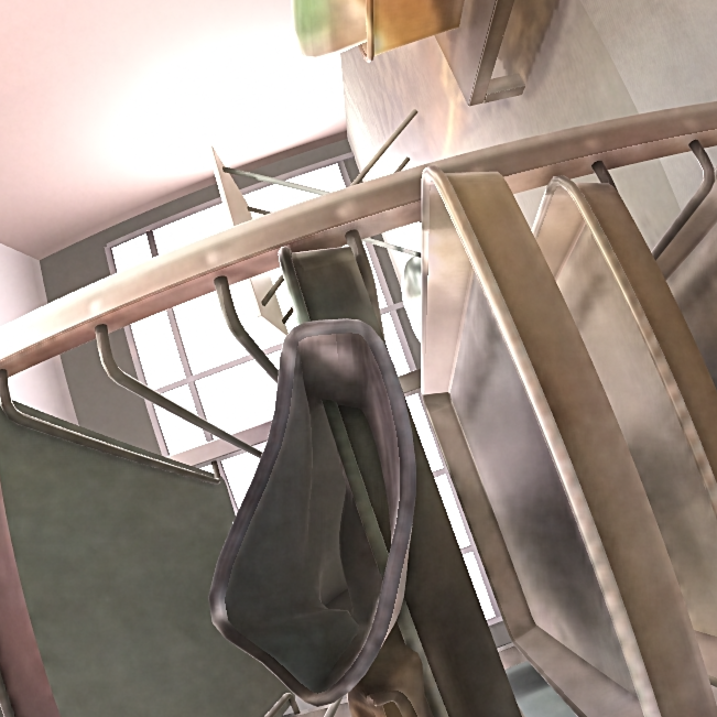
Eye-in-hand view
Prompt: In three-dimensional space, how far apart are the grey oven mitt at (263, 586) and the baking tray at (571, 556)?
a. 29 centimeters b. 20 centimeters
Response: a.

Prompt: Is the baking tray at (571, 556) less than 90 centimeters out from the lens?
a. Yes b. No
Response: a.

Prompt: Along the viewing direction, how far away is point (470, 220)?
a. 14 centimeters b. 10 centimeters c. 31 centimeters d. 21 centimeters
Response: c.

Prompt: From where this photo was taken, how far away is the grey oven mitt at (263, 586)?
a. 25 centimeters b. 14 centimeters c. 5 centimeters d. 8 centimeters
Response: a.

